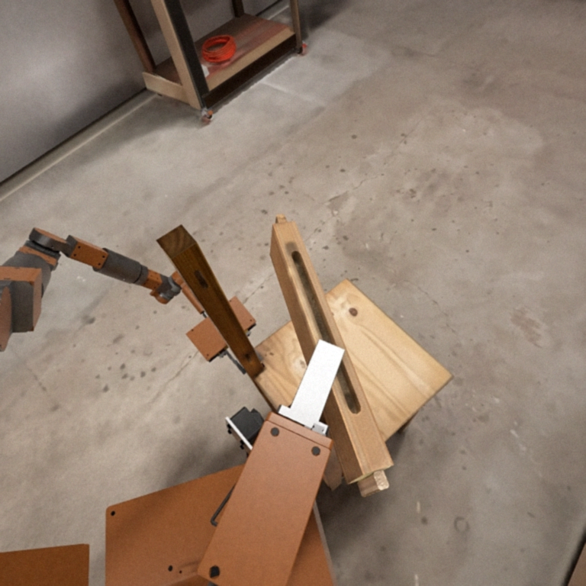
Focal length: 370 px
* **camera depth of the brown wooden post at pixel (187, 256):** 50.7 centimeters
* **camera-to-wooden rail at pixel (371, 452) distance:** 27.2 centimeters
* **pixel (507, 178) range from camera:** 180.8 centimeters
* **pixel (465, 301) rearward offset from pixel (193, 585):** 86.1 centimeters
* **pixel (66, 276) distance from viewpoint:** 179.7 centimeters
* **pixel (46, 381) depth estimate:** 151.7 centimeters
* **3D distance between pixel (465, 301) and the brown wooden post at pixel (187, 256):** 130.5 centimeters
